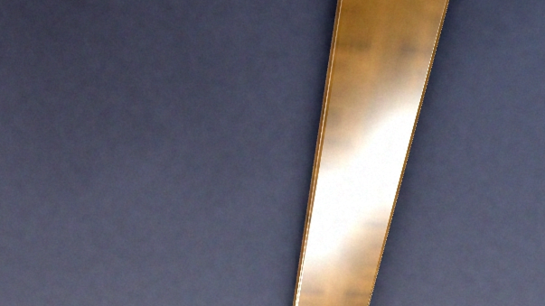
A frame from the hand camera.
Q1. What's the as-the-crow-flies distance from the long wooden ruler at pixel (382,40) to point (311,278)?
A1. About 0.073 m, straight-line.

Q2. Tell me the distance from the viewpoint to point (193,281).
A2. Depth: 0.155 m.

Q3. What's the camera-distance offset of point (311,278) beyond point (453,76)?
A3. By about 0.028 m.

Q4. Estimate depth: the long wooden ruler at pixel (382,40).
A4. Maybe 0.110 m.

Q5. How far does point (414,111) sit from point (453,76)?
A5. They're about 0.013 m apart.

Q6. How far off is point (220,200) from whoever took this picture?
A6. Roughly 0.139 m.

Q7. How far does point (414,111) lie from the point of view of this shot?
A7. I'd say 0.118 m.

